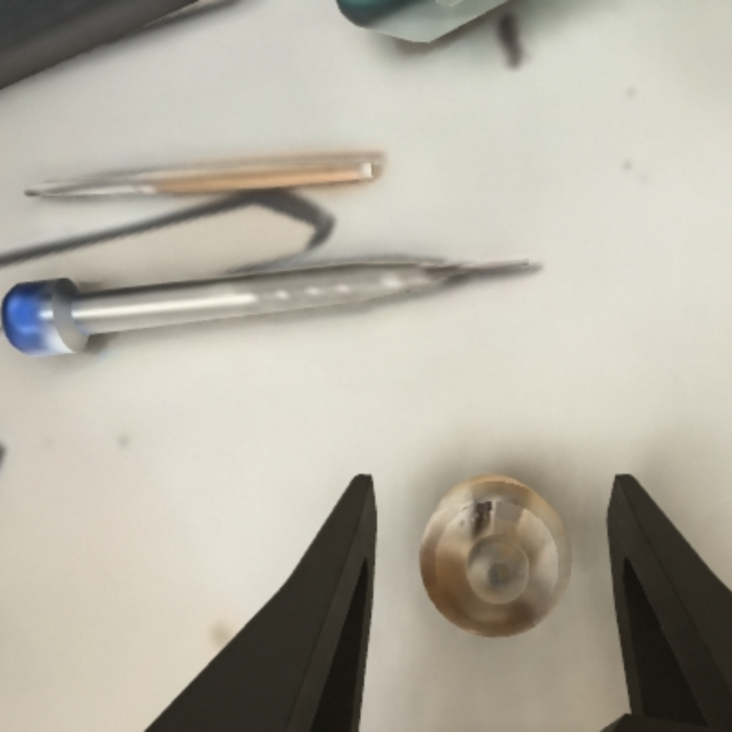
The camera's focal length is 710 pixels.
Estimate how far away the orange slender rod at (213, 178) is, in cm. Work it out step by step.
True size ~ 8.6 cm
Edges: (23, 190), (373, 169)
Apparent size = sqrt((373 - 23)**2 + (190 - 169)**2) = 351 px
Depth = focal length * true size / apparent size = 710 * 8.6 / 351 = 17.4 cm
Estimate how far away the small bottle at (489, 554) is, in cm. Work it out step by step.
True size ~ 2.8 cm
Edges: (433, 512), (557, 605)
Apparent size = sqrt((557 - 433)**2 + (605 - 512)**2) = 155 px
Depth = focal length * true size / apparent size = 710 * 2.8 / 155 = 12.8 cm
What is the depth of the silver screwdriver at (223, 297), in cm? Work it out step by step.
True size ~ 12.0 cm
Edges: (2, 322), (528, 264)
Apparent size = sqrt((528 - 2)**2 + (322 - 264)**2) = 529 px
Depth = focal length * true size / apparent size = 710 * 12.0 / 529 = 16.1 cm
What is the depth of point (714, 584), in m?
0.100
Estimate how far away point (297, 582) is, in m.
0.100
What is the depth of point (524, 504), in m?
0.127
